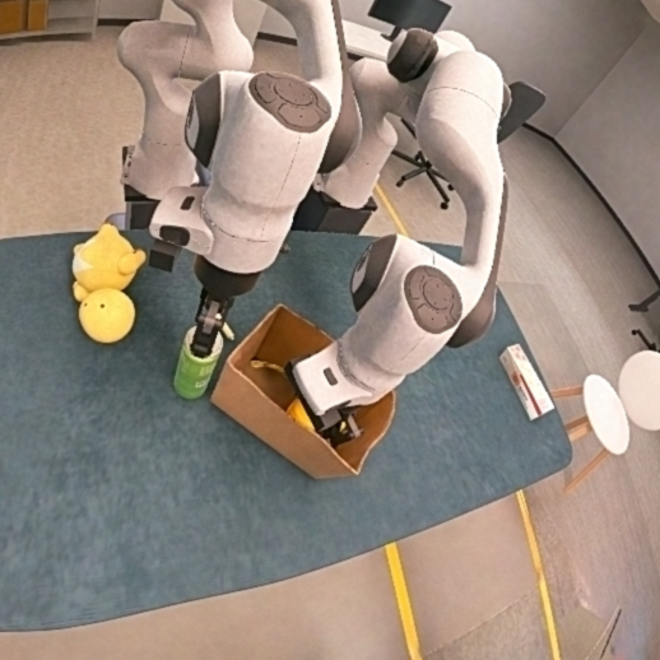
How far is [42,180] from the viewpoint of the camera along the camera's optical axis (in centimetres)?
169.9

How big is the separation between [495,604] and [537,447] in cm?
102.5

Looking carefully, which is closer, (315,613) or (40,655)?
(40,655)

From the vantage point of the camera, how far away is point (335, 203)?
3.623ft

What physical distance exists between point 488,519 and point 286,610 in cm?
100.7

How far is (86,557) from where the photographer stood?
46.4 centimetres

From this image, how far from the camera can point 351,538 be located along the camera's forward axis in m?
0.648

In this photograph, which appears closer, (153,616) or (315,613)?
(153,616)

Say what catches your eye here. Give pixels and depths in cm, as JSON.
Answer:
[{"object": "yellow plush toy", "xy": [97, 270], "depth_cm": 62.1}]

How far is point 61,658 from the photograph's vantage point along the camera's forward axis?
0.791 metres

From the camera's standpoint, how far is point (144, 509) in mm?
541

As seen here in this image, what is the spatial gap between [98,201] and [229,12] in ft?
4.867

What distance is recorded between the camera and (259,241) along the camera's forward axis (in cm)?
37.4

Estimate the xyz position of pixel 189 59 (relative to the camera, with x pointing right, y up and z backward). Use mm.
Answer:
(-231, 492, -630)

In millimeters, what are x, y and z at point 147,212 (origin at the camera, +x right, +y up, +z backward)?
(-406, 279, -887)

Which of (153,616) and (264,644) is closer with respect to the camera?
(153,616)

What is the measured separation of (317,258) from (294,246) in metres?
0.058

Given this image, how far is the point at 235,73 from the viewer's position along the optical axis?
13.71 inches
